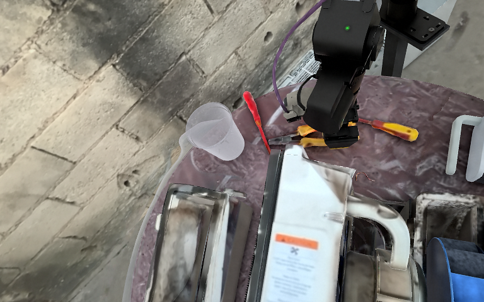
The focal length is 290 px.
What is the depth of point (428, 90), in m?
0.65
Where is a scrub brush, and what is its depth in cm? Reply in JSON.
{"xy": [477, 146], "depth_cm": 53.9}
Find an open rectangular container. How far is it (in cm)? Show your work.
Location: (184, 268)
Edge pixels: (155, 240), (243, 252)
Apparent size = √((243 - 155)² + (252 - 240)²) = 89 px
Real size ≈ 19.2 cm
Distance from the camera = focal length · real size / apparent size = 290 · 19.2 / 89 = 62.6 cm
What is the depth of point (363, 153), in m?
0.65
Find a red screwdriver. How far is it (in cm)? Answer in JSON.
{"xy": [256, 117], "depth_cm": 75.6}
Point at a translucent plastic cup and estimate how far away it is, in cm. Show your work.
Location: (218, 133)
Edge pixels: (189, 116), (244, 142)
Apparent size = √((244 - 189)² + (142 - 116)²) = 61 px
Real size ≈ 15.2 cm
Distance from the camera = focal length · real size / apparent size = 290 · 15.2 / 61 = 72.3 cm
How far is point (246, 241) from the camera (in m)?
0.66
